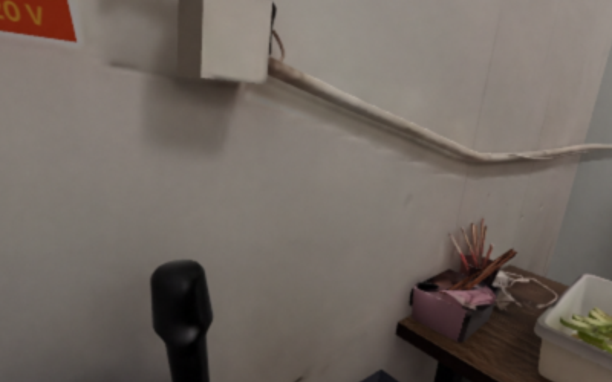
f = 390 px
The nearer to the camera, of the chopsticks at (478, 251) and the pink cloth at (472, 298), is the pink cloth.
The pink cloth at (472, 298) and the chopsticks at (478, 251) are 21.4 centimeters apart.
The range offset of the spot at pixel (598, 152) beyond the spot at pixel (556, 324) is 86.2 centimeters.
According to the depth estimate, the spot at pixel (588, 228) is 186.1 centimeters from the camera.
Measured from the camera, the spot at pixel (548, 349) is 71.5 centimeters away.
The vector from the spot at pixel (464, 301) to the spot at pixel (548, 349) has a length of 15.5 centimeters.
